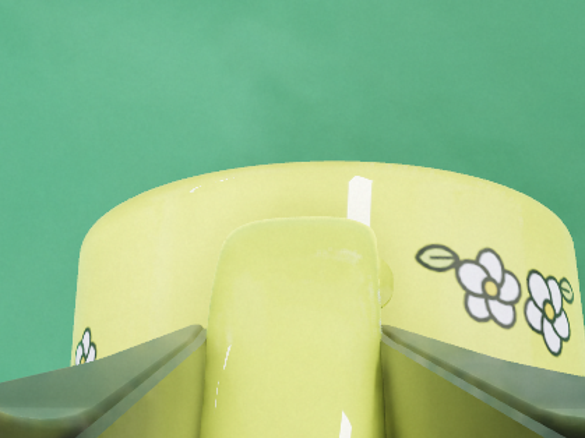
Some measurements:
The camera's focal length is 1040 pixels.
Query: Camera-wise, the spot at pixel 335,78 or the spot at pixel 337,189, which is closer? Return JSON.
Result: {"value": "spot at pixel 337,189"}
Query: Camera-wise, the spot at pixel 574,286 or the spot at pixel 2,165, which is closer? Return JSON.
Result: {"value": "spot at pixel 574,286"}
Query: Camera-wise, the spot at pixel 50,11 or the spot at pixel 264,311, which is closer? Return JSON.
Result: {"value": "spot at pixel 264,311"}
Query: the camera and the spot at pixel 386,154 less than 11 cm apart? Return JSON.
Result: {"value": false}
